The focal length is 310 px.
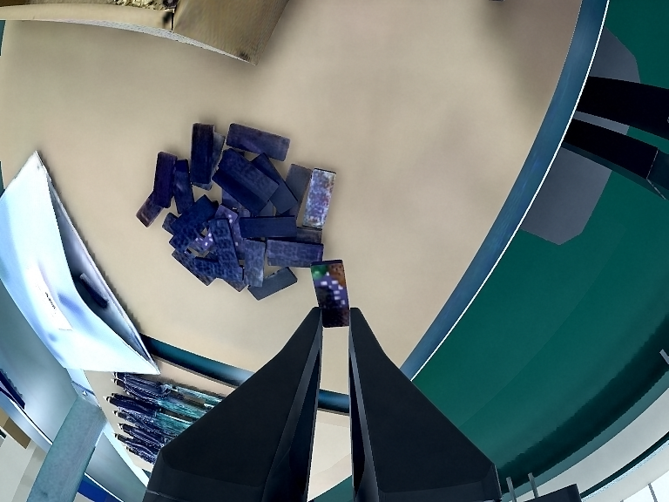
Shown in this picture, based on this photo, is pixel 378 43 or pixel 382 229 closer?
pixel 378 43

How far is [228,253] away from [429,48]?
0.132 meters

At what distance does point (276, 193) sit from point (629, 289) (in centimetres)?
189.4

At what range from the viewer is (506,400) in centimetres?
152.3

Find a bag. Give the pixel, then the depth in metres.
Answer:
(30,243), 0.144 metres

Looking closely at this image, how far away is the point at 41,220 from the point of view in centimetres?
13.4

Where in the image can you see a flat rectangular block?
(333,283)

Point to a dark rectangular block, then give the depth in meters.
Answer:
[253, 140], 0.122 meters

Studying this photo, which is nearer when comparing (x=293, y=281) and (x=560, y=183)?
(x=293, y=281)

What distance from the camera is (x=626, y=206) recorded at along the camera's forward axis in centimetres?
86.5

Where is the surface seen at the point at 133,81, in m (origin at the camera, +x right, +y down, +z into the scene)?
(-0.096, -0.081, 0.108)

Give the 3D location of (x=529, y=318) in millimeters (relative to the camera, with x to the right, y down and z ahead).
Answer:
(879, 305, 1162)

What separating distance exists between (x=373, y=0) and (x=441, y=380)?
5.154 ft

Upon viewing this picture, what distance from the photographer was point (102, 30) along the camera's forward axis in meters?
0.092

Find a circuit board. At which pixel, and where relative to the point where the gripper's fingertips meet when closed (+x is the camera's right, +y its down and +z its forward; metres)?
[142,383], offset (-0.166, 0.089, 0.100)

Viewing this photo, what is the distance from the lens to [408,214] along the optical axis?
14.1 centimetres

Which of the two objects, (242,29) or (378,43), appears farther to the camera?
(378,43)

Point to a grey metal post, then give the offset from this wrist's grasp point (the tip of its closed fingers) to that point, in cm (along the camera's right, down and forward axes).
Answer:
(75, 445), offset (-31.8, 21.4, 11.3)

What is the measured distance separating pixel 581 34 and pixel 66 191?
0.990 feet

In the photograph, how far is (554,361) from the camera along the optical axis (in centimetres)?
134.4

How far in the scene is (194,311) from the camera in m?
0.177

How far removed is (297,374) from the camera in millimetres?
63
